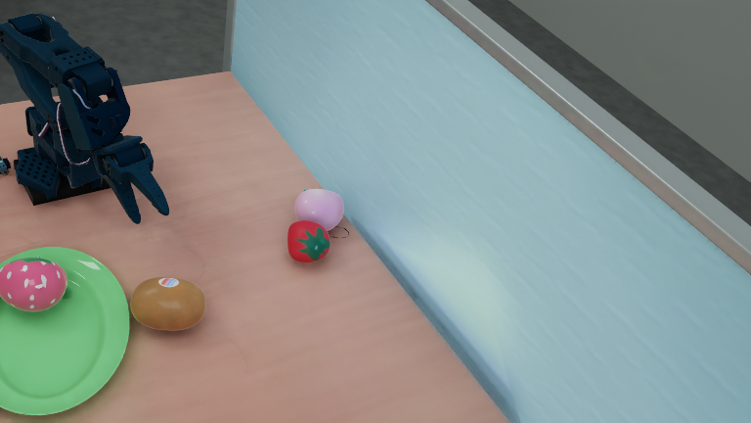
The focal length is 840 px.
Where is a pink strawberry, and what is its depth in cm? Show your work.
Position in the image: (36, 276)
Endpoints: (36, 257), (36, 311)
Size in pixels = 311 - 257 = 54 px
True size ≈ 5.5 cm
Depth = focal length * true size / size in pixels = 840 * 5.5 / 54 = 85.6 cm
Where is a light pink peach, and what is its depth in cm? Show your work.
Position in the image: (327, 201)
Endpoints: (296, 199), (342, 215)
Size in pixels = sqrt((342 - 296)^2 + (215 - 199)^2) = 49 px
True size ≈ 6.1 cm
Depth = focal length * true size / size in pixels = 840 * 6.1 / 49 = 104.6 cm
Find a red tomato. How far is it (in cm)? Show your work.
Position in the image: (304, 241)
Endpoints: (287, 241), (330, 241)
Size in pixels = 330 - 287 = 43 px
True size ≈ 5.1 cm
Depth = focal length * true size / size in pixels = 840 * 5.1 / 43 = 99.6 cm
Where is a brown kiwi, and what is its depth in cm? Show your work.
Position in the image: (174, 295)
Endpoints: (130, 304), (206, 304)
Size in pixels = 206 - 130 = 76 px
True size ≈ 7.8 cm
Depth = focal length * true size / size in pixels = 840 * 7.8 / 76 = 86.2 cm
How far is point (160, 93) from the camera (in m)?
1.243
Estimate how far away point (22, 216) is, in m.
0.994
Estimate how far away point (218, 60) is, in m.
2.781
